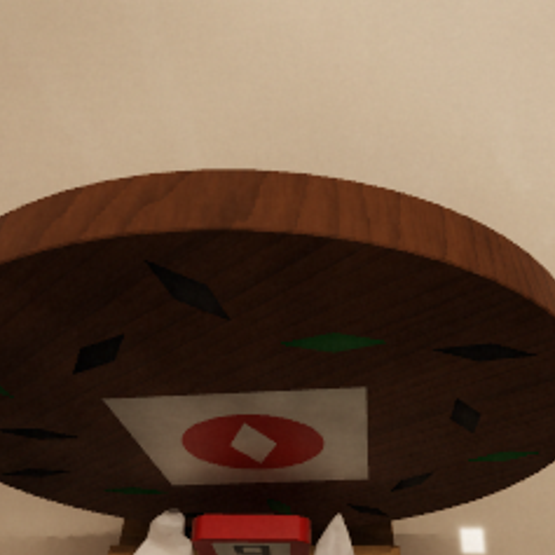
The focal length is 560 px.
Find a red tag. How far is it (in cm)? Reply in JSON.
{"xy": [249, 544], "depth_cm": 12.3}
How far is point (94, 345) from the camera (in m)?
0.09
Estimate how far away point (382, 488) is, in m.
0.14
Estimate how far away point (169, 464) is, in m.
0.13
